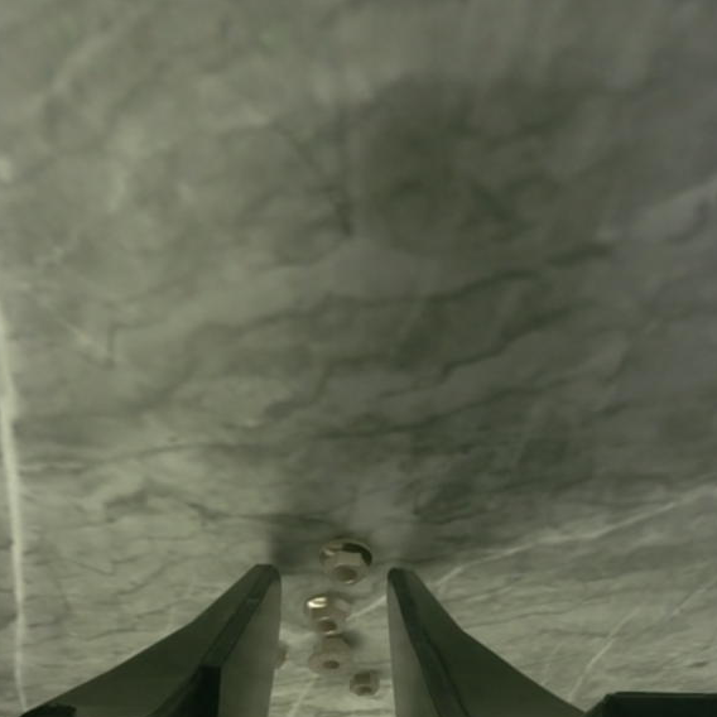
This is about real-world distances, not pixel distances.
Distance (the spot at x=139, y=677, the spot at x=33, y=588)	88 mm
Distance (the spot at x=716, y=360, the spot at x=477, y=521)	55 mm
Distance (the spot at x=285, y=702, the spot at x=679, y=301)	154 mm
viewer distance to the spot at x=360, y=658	175 mm
